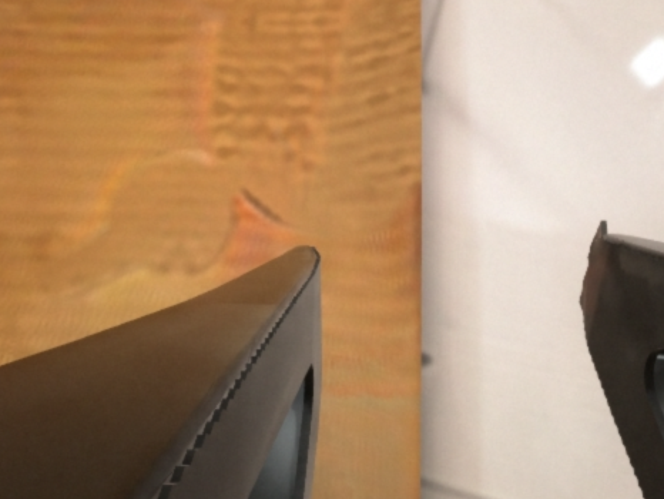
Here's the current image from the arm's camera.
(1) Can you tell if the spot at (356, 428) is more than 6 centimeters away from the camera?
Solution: yes
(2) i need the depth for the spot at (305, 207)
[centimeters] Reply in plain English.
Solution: The spot at (305, 207) is at a depth of 16.4 centimeters.
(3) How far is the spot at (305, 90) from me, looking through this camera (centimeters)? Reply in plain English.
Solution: In this image, the depth of the spot at (305, 90) is roughly 17.4 centimeters.
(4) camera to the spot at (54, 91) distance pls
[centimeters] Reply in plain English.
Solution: The estimated depth of the spot at (54, 91) from the camera is 17.7 centimeters.
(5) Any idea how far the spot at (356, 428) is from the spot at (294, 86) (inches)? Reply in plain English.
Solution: The 3D distance between the spot at (356, 428) and the spot at (294, 86) comes to 4.0 inches.
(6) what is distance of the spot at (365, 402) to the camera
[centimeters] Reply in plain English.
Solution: Looking through the camera, the spot at (365, 402) is about 14.5 centimeters away.
